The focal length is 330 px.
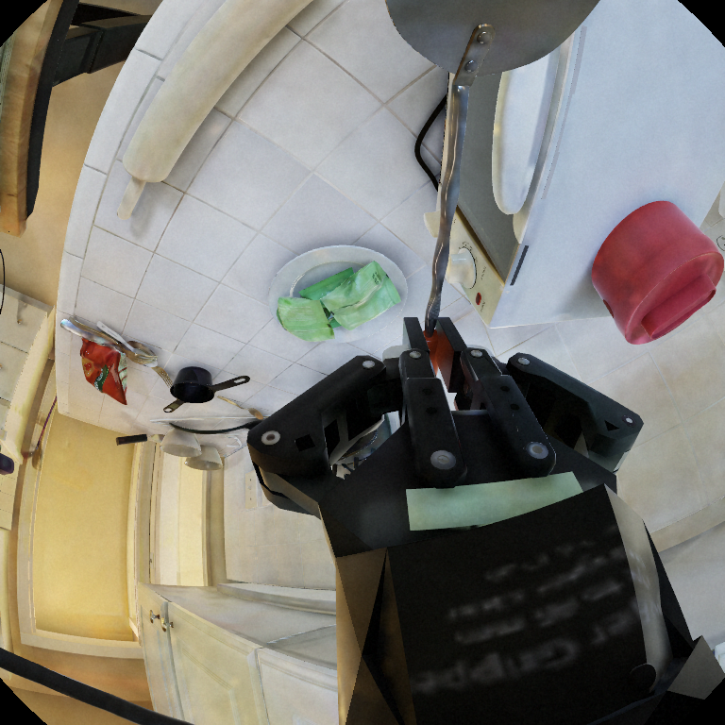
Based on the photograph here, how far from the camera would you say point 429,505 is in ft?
0.218

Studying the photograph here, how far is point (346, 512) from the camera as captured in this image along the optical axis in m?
0.070

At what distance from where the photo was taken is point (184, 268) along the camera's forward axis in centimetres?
41.9

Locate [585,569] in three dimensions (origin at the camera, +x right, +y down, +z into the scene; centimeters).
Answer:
(2.9, 2.7, 3.0)

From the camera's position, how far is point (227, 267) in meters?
0.434

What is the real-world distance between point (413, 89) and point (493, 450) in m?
0.353

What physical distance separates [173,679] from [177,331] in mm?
701

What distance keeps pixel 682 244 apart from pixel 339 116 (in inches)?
13.06

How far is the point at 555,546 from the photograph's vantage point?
0.036m

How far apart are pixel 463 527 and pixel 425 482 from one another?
0.014 m

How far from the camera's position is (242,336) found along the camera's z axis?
0.569 meters

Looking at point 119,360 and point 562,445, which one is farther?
point 119,360

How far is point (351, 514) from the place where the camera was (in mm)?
69

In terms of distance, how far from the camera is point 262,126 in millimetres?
276

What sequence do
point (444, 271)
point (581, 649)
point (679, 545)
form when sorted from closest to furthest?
point (581, 649)
point (444, 271)
point (679, 545)

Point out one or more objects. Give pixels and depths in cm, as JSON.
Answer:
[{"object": "red container", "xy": [633, 276], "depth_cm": 17.7}, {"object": "wooden rolling pin", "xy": [204, 57], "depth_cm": 16.4}, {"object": "green sachet", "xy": [299, 319], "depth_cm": 47.9}]

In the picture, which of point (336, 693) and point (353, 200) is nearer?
point (336, 693)

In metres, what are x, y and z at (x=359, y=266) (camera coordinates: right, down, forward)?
(-0.005, -0.136, 0.457)
